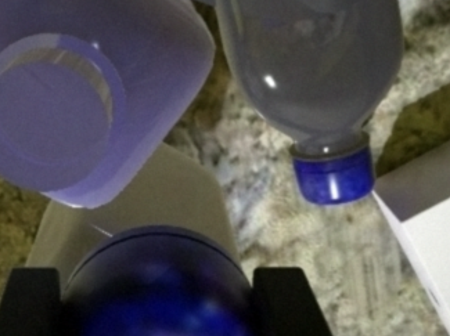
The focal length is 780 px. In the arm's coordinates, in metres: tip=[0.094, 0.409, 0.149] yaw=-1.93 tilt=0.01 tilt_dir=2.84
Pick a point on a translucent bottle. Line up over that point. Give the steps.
Translucent bottle: pixel (63, 33)
Spot straight below the gripper: (152, 151)
Offset right in the picture ≈ -0.020 m
Offset up in the picture ≈ 0.036 m
Picture right, in the arm's axes = (cos(yaw), sin(yaw)) = (cos(-1.93), sin(-1.93)) = (-0.352, -0.936)
Picture up, in the arm's axes = (-sin(yaw), cos(yaw)) = (0.936, -0.352)
Move = offset right × picture right + offset up × picture up = -0.020 × (-0.352, -0.936) + 0.036 × (0.936, -0.352) = (0.041, 0.006) m
New position = tip + move = (0.094, 0.409) + (0.041, 0.006) = (0.135, 0.415) m
Distance to move = √(0.041² + 0.006²) = 0.041 m
Lined up before the move (within 0.02 m)? 0.041 ≥ 0.02, so no
